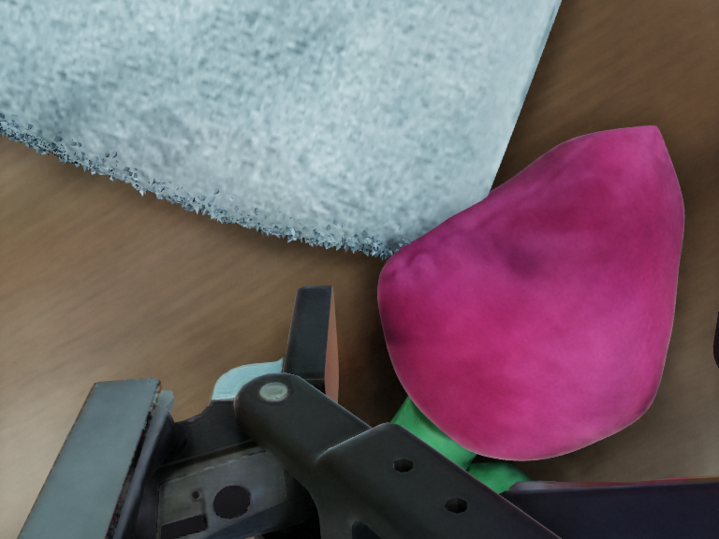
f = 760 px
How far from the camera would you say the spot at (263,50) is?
14.6 centimetres
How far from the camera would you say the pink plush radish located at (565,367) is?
14.0 centimetres
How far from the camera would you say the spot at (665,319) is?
15.0 centimetres
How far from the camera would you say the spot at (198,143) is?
15.1 centimetres
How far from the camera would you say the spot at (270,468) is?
11.1 centimetres
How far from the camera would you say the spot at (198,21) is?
14.5 centimetres
